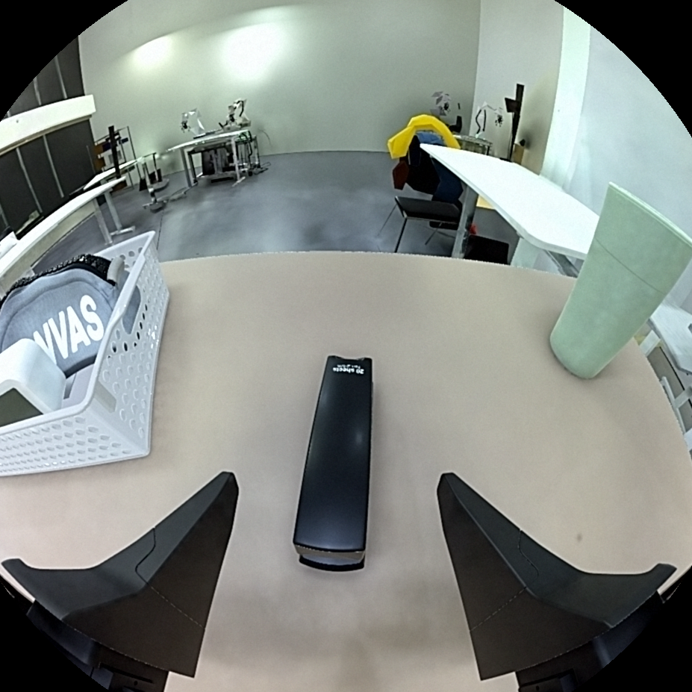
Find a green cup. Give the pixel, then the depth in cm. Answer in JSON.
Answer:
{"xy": [643, 267], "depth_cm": 10.8}

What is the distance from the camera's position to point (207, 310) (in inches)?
9.95

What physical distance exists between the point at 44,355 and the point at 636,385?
57.9cm

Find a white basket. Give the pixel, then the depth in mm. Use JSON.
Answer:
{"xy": [89, 420], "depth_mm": 106}

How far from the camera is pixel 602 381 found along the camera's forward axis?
19.5 centimetres

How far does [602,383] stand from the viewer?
19.3cm

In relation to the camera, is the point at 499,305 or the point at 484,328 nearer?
the point at 484,328

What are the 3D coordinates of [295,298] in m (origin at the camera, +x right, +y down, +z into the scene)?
(-0.048, -0.044, 0.261)

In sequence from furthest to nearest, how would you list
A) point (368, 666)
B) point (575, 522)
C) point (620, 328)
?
point (620, 328)
point (575, 522)
point (368, 666)

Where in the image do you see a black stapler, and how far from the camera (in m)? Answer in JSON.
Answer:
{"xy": [331, 512], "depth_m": 0.093}

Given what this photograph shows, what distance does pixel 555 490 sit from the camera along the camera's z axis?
0.137 m

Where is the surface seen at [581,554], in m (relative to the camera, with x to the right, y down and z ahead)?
(0.155, 0.134, 0.102)

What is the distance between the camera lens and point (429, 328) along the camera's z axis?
236 millimetres

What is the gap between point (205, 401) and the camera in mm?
185

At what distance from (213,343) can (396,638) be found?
0.247m

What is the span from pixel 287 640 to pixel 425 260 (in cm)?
35.9

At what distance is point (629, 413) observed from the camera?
0.168 m

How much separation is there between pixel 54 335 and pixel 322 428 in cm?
27.9

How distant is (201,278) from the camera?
0.957ft

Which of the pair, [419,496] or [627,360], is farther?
[627,360]
